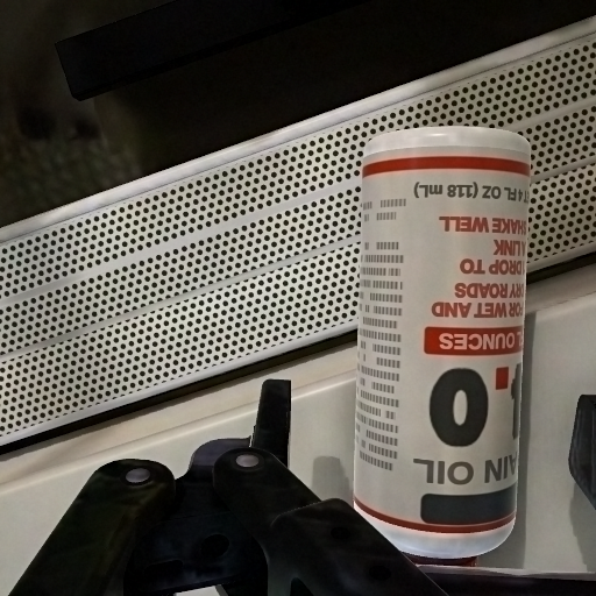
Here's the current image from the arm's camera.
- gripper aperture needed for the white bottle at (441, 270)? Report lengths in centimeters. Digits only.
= 4.0
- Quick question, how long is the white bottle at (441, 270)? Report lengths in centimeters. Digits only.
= 10.1
